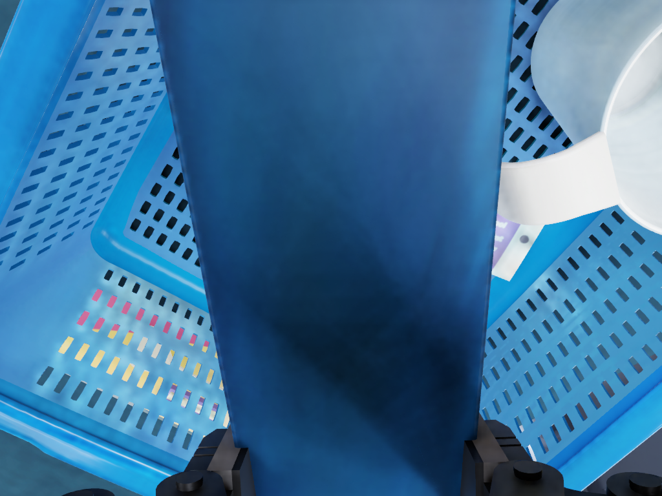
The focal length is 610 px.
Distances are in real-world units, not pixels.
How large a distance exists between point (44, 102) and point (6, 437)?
0.941 feet

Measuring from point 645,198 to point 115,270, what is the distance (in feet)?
0.785

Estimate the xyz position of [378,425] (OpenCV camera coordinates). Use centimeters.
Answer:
(1.0, 3.7, 12.6)

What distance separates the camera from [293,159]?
0.098 m

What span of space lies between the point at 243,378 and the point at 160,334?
7.34 inches

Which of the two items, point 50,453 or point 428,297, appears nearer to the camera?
point 428,297

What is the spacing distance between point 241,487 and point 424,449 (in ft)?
0.127

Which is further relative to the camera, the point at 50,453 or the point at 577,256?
the point at 577,256

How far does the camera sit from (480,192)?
0.332 ft

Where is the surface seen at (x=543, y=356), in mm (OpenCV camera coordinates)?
(102, 52, 293)

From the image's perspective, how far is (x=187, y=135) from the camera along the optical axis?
0.317ft

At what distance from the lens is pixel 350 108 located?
0.094 metres

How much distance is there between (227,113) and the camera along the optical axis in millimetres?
95

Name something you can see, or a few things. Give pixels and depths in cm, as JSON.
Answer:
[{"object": "blue basket", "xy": [85, 226], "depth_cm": 28.9}]

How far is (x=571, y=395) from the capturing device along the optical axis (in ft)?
0.889

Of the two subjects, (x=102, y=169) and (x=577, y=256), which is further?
(x=577, y=256)

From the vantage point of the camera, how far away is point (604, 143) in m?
0.179

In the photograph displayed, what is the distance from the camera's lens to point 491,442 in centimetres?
12.6
